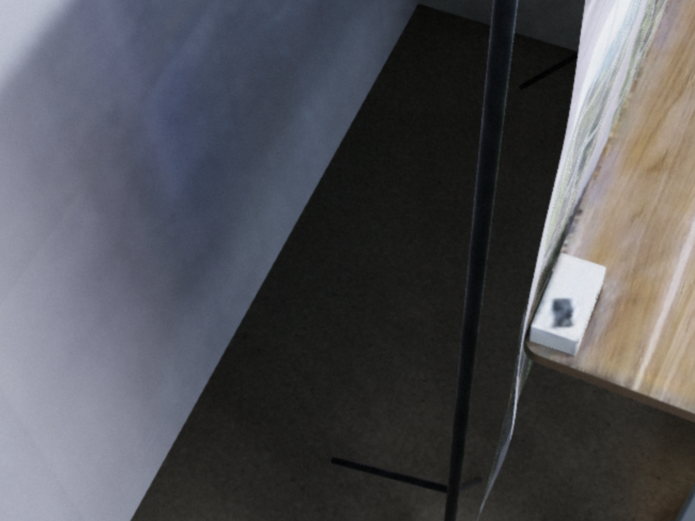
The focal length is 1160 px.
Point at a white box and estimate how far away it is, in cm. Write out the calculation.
Pixel: (578, 294)
Edges: (550, 347), (583, 259)
Apparent span = sqrt((583 - 550)**2 + (347 - 259)**2) = 94 px
True span ~ 14.6 cm
Distance from the camera = focal length * true span / apparent span = 1160 * 14.6 / 94 = 180.2 cm
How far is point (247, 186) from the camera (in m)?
2.540
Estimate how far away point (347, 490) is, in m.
2.504
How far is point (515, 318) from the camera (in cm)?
274.6
